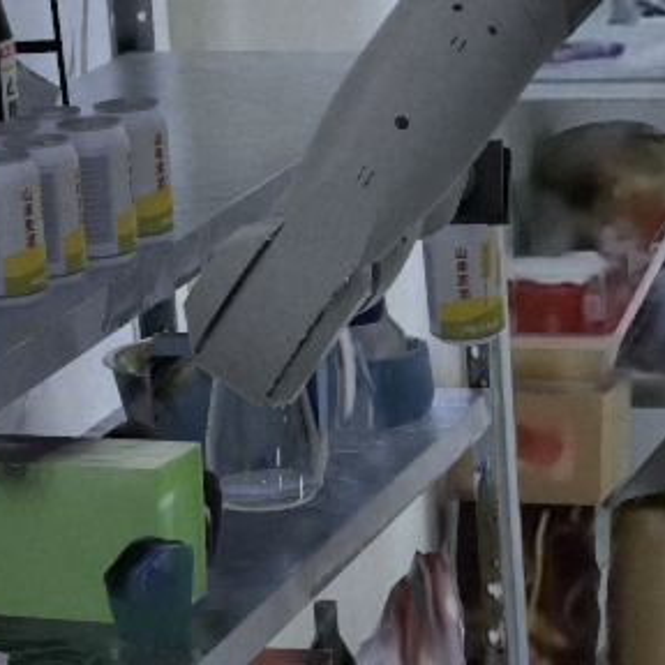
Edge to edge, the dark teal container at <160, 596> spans 0.08 m.
